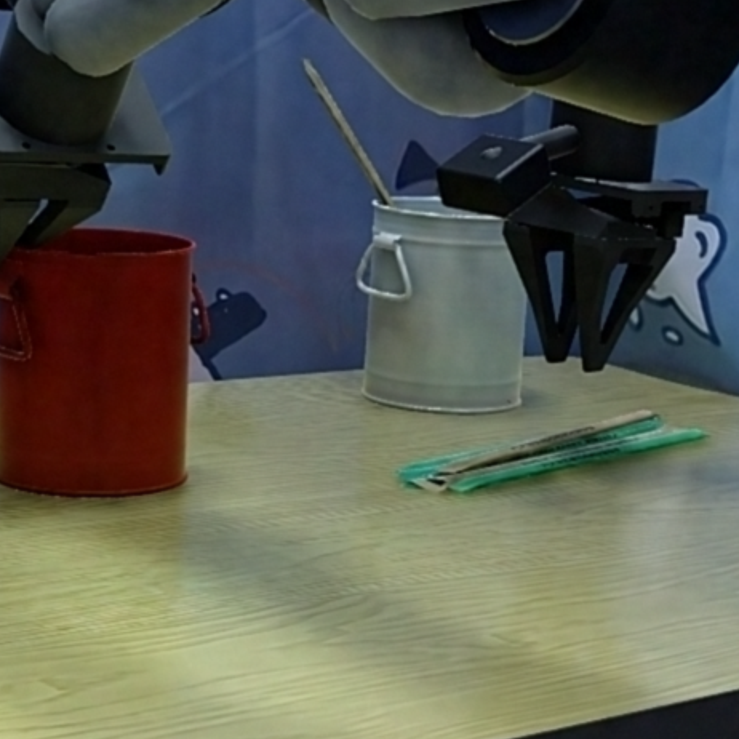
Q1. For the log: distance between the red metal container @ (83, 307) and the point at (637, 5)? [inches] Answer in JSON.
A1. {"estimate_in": 17.9}

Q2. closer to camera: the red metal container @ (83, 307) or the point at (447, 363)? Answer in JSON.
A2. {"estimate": "red metal container @ (83, 307)"}

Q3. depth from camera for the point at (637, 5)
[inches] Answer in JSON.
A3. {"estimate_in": 30.4}

